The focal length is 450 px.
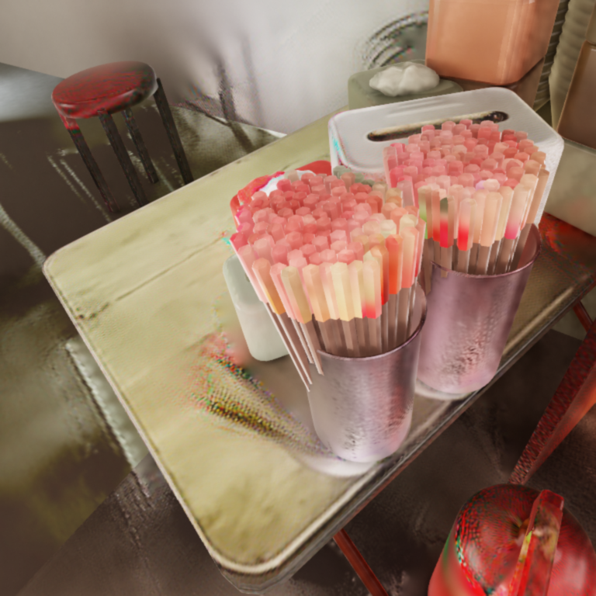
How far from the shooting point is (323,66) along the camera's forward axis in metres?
1.524

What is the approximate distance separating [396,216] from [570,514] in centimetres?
42.0

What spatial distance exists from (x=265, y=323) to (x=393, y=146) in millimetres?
202

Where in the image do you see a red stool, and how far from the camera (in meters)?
(99, 81), 1.286 meters

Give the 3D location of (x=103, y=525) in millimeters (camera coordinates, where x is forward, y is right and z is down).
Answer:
(856, -371, 435)

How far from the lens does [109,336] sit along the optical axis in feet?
1.752

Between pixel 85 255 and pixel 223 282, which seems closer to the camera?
pixel 223 282

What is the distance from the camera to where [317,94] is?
5.287ft

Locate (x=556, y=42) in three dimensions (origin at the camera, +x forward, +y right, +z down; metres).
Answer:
(0.619, 0.356, -0.353)

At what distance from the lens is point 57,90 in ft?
4.204

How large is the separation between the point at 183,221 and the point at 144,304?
170 millimetres

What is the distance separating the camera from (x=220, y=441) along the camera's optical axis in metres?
0.423

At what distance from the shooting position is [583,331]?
1.026 meters

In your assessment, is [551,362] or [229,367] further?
[551,362]

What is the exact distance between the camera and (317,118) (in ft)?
5.525

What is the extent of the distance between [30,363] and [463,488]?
1.061 m

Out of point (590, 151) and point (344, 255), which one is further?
point (590, 151)

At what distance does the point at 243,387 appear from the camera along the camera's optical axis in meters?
0.461
